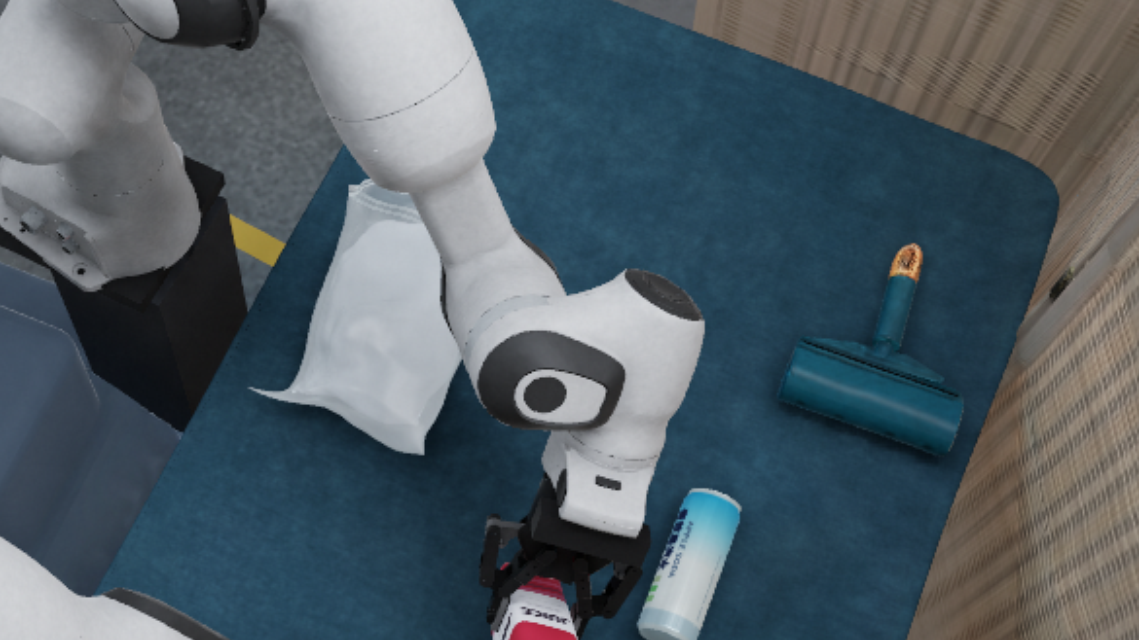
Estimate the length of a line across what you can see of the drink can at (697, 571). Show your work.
Physical size ≈ 5.5 cm
Opposite edges: (662, 559), (718, 579)
Apparent size = √((718 − 662)² + (579 − 559)²) = 59 px
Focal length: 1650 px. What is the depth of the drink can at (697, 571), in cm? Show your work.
Depth = focal length × physical size / apparent size = 1650 × 5.5 / 59 = 153.8 cm
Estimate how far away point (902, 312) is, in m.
1.654
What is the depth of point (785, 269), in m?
1.708
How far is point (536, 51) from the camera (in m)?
1.806
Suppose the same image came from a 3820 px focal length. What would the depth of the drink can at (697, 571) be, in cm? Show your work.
Depth = focal length × physical size / apparent size = 3820 × 5.5 / 59 = 356.1 cm
